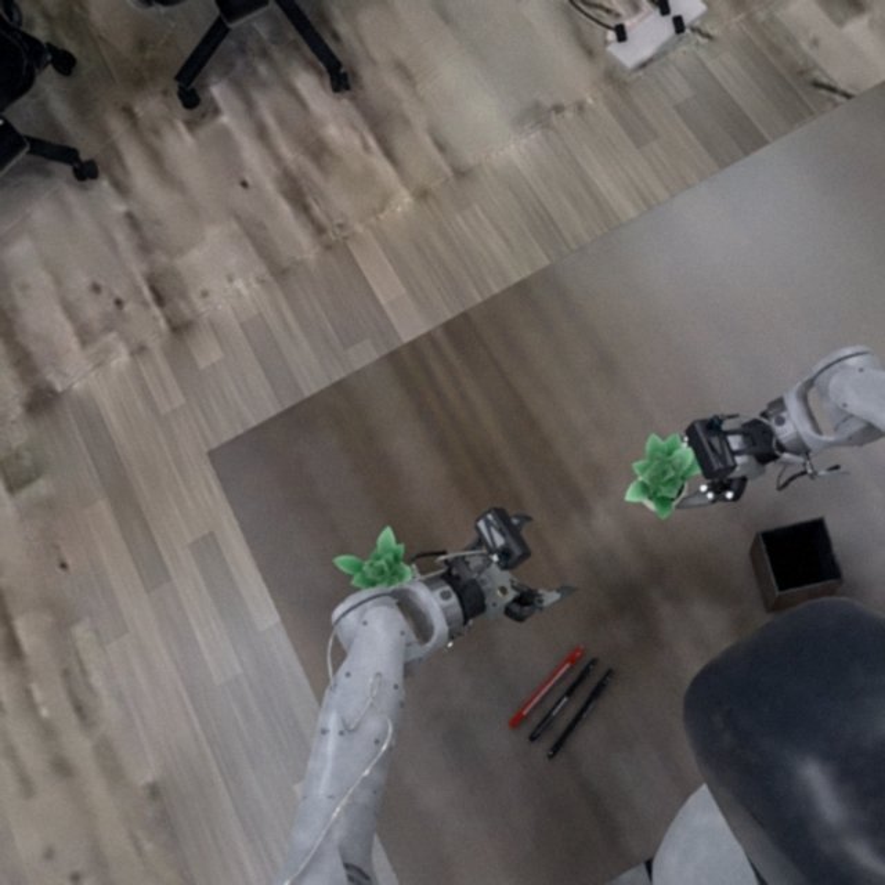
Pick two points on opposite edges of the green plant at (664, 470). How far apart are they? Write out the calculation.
Actual size ≈ 8.9 cm
Edge pixels: (644, 504), (681, 444)
Apparent size = √((681 - 644)² + (504 - 444)²) = 70 px
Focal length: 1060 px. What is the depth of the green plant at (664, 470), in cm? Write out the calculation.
Depth = focal length · actual size / apparent size = 1060 · 8.9 / 70 = 134.8 cm
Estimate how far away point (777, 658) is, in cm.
62.4
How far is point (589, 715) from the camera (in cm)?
142.9
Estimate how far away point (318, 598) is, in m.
1.551
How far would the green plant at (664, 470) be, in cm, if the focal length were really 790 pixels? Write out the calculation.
Depth = focal length · actual size / apparent size = 790 · 8.9 / 70 = 100.4 cm
